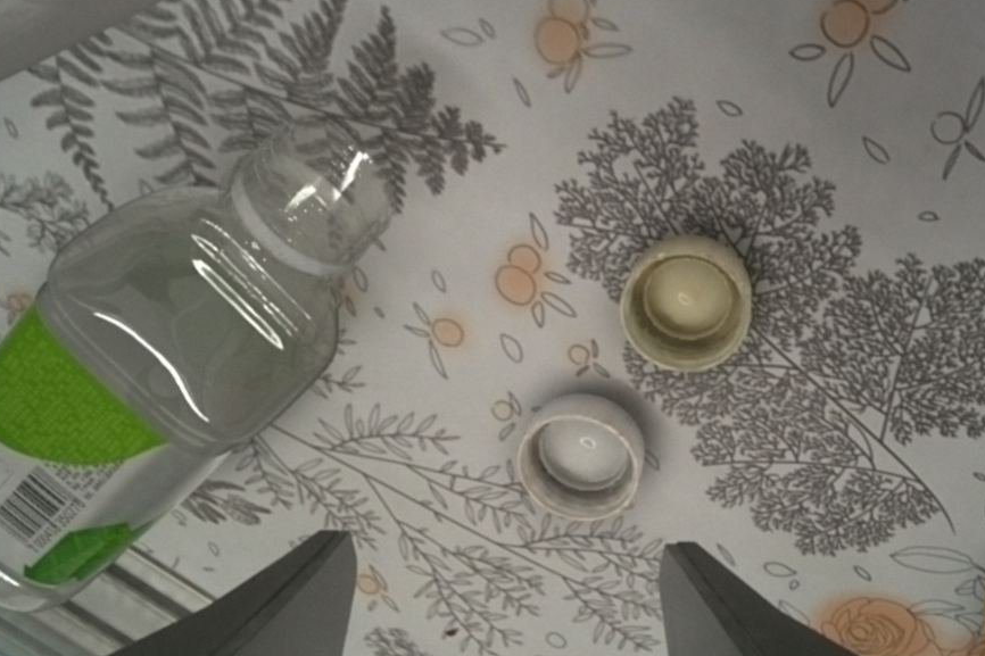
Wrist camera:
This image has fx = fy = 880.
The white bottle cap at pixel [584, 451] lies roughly 0.098 metres from the fingertips.
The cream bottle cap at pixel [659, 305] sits 0.091 metres from the gripper's fingertips.
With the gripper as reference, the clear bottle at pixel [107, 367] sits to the left.
